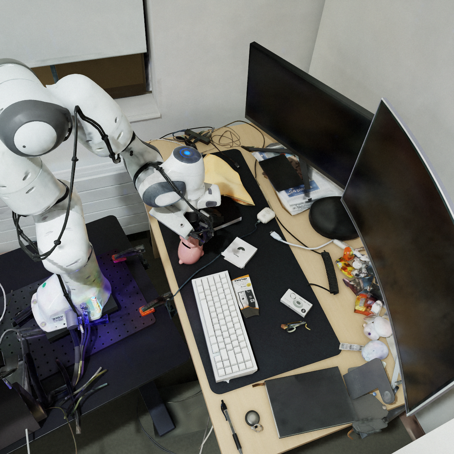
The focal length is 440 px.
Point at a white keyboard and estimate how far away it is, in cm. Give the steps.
Position in the image: (214, 291)
Opposite edges: (211, 274), (237, 377)
Apparent span = √((237 − 211)² + (377 − 274)²) = 106 px
Physical span ≈ 31.9 cm
Depth = focal length × physical span / apparent span = 440 × 31.9 / 106 = 132.4 cm
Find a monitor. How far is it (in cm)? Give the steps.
Position in the image: (407, 230)
Opposite edges: (373, 116), (448, 390)
Apparent span = √((448 − 373)² + (390 − 116)²) = 284 px
Physical span ≈ 72.8 cm
Depth = focal length × physical span / apparent span = 440 × 72.8 / 284 = 112.8 cm
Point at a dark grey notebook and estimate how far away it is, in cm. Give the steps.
Position in the image: (294, 416)
Opposite edges: (271, 409), (347, 393)
Apparent span = √((347 − 271)² + (409 − 393)²) = 78 px
Physical span ≈ 21.4 cm
Depth = focal length × physical span / apparent span = 440 × 21.4 / 78 = 120.7 cm
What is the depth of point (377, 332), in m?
1.264
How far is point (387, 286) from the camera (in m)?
1.249
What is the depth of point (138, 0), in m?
1.533
